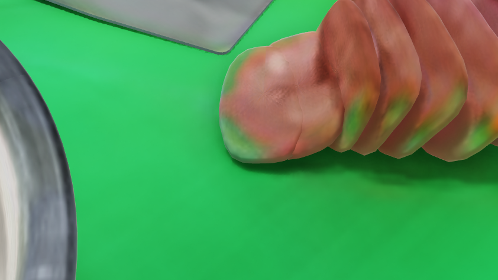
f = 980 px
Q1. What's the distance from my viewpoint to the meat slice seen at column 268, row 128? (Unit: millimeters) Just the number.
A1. 290

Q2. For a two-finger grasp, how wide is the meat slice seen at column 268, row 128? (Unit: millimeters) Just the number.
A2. 24

